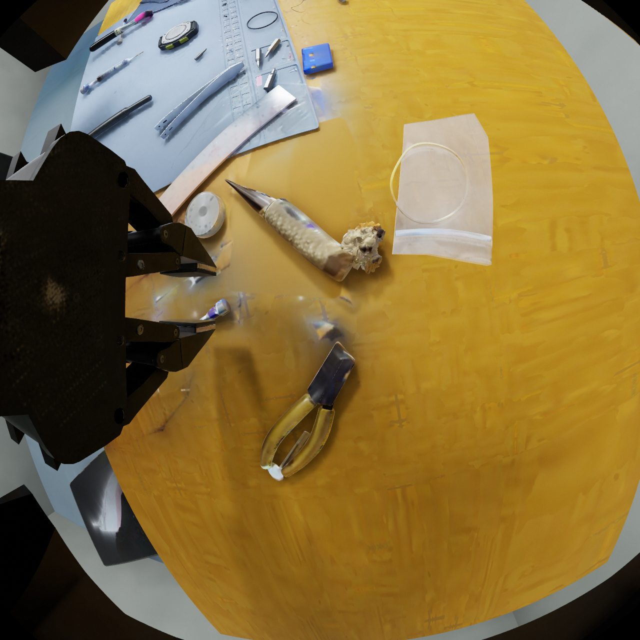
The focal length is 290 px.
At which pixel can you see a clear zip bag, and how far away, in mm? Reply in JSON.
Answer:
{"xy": [449, 148], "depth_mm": 174}

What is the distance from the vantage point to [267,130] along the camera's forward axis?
7.50 inches

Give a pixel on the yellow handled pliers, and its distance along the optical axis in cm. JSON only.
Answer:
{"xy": [331, 371], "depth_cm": 18.5}

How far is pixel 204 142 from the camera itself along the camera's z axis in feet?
0.644

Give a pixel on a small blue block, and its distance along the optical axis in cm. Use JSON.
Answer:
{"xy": [318, 61], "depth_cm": 17.5}

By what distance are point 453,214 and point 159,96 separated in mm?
288

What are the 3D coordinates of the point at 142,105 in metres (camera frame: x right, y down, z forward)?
(-0.179, -0.215, 0.202)

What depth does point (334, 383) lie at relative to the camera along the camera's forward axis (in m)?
0.186

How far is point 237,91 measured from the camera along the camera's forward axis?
0.191 m

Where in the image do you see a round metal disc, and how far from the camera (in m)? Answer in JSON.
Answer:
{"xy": [205, 209], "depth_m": 0.192}

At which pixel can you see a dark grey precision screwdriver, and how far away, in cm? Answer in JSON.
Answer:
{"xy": [97, 130], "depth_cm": 19.9}

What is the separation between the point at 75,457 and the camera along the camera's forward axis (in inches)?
2.01

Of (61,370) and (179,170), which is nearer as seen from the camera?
(61,370)

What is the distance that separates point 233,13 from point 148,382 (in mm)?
369

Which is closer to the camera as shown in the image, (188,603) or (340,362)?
(340,362)

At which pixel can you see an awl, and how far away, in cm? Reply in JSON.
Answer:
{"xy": [353, 250], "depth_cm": 17.4}

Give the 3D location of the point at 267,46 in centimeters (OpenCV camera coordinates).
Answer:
(-4.8, -25.2, 18.4)

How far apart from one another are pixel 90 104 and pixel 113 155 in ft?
1.131

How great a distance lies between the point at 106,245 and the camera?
0.065 meters

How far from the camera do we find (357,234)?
0.558 feet

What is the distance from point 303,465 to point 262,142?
0.791 ft

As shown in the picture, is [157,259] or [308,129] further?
[308,129]

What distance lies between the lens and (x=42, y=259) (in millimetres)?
44
